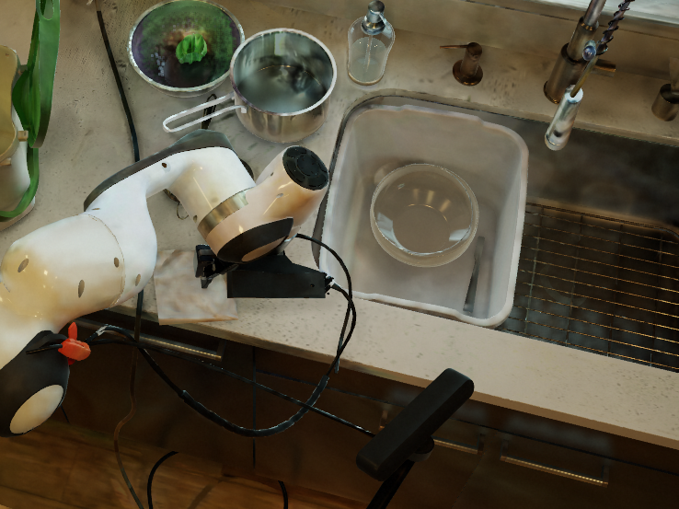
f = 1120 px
What is the width of the bowl at pixel (404, 217)?
A: 0.19 metres
B: 0.27 metres
=> A
Give the depth of the sink grid relative to the camera.
A: 3.14 metres
B: 1.98 metres
C: 4.97 metres
D: 7.88 metres
=> B
